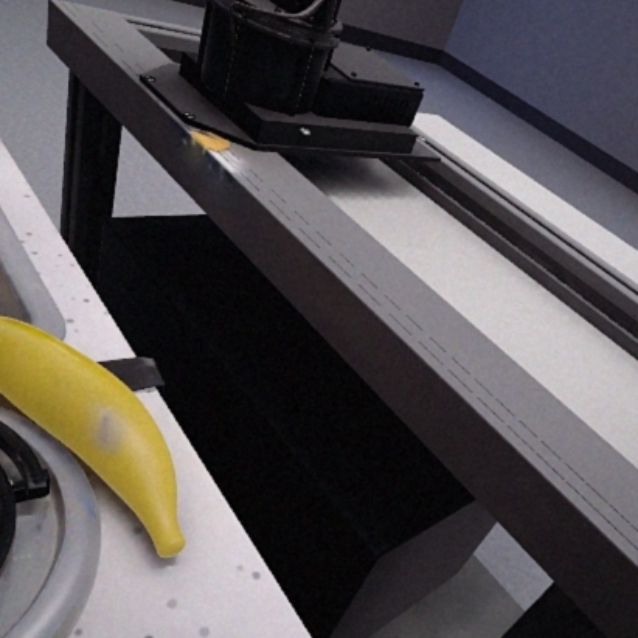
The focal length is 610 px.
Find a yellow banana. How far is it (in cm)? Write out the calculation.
Pixel: (145, 483)
Edges: (64, 443), (123, 383)
Size in the image = sqrt((123 - 64)^2 + (443 - 383)^2) = 84 px
True size: about 3.1 cm
Distance = focal length * true size / size in the image = 610 * 3.1 / 84 = 22.5 cm
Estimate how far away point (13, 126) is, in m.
1.54
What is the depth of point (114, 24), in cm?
57.2
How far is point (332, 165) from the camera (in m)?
0.62
